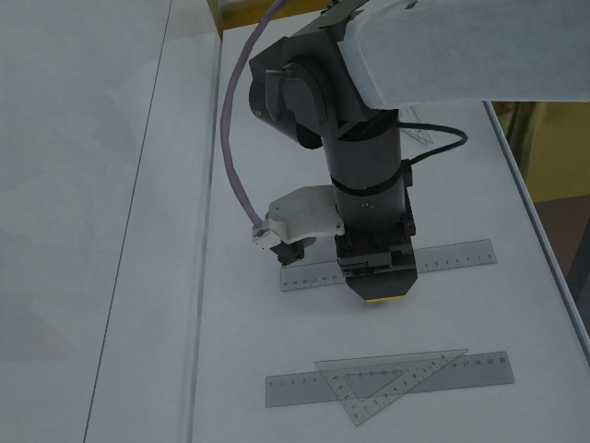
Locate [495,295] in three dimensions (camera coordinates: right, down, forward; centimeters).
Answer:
(18.3, 6.8, 48.8)

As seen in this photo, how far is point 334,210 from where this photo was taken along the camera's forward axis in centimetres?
45.3

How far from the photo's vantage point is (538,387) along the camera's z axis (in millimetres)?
432

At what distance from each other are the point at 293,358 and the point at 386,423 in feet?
0.33

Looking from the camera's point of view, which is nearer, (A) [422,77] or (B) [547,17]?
(B) [547,17]

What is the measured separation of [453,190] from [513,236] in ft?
0.27

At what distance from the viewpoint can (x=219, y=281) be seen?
0.56 metres

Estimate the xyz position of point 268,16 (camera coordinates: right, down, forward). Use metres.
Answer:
(-0.021, -0.164, 0.425)

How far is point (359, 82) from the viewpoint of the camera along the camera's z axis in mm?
294

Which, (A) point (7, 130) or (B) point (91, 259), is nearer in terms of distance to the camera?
(A) point (7, 130)

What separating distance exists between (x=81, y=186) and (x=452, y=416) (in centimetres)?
33.4

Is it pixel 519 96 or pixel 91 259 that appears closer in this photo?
pixel 519 96

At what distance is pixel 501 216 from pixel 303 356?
244mm

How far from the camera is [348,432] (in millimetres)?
440

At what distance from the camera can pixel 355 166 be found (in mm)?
378

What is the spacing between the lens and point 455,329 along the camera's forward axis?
1.562ft

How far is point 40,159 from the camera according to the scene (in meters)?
0.32
